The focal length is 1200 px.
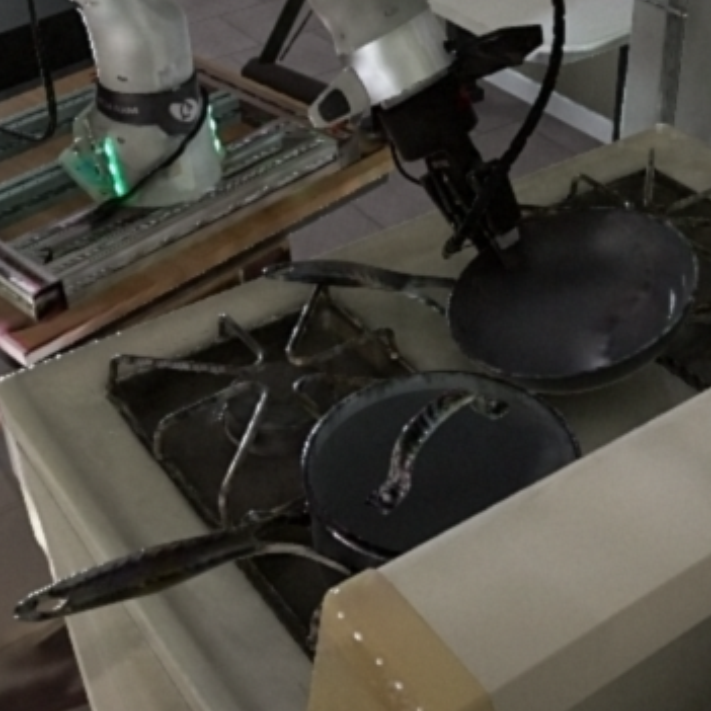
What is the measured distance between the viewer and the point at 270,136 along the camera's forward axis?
64.16 inches

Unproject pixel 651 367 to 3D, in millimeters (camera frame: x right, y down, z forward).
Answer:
(243, 10, 979)

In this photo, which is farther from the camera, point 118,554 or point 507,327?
point 507,327

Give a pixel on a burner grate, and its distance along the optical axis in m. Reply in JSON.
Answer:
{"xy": [319, 294], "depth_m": 1.030}

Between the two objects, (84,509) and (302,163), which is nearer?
(84,509)

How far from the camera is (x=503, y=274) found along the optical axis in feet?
3.44

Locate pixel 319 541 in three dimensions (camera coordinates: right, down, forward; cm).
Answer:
(-2.1, 11.1, 72.1)

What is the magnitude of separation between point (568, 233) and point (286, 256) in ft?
2.02

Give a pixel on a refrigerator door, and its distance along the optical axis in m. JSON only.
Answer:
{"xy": [655, 49], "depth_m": 1.311}

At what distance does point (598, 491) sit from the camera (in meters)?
0.48

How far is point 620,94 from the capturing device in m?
2.76

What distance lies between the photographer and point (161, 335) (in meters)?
1.04

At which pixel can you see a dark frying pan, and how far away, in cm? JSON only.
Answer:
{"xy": [594, 308], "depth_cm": 100.0}

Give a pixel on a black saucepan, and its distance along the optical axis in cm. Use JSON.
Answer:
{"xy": [223, 547], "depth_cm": 66.5}

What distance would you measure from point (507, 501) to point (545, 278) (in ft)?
1.92

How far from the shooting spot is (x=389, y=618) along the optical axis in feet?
1.43

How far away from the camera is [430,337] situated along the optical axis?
1028 millimetres

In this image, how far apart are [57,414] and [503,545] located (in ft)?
1.89

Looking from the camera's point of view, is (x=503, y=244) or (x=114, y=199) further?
(x=114, y=199)

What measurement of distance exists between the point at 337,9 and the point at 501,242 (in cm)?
23.2

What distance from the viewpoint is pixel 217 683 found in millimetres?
744
